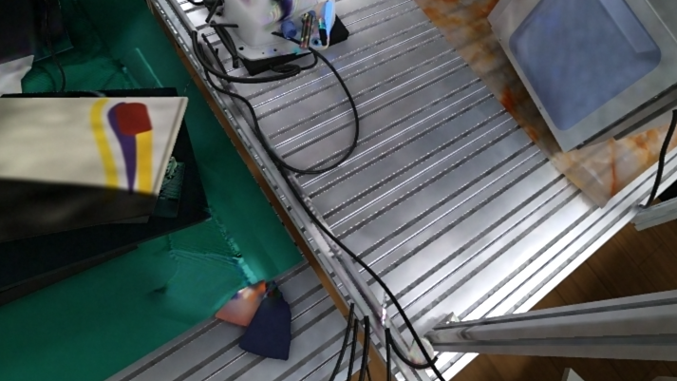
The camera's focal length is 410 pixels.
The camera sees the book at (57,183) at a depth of 53.3 centimetres.
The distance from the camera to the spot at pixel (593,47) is 63.8 centimetres.
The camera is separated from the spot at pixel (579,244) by 72.4 centimetres.
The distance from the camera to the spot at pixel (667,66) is 56.3 centimetres.
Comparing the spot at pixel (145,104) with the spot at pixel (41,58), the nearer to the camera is the spot at pixel (145,104).
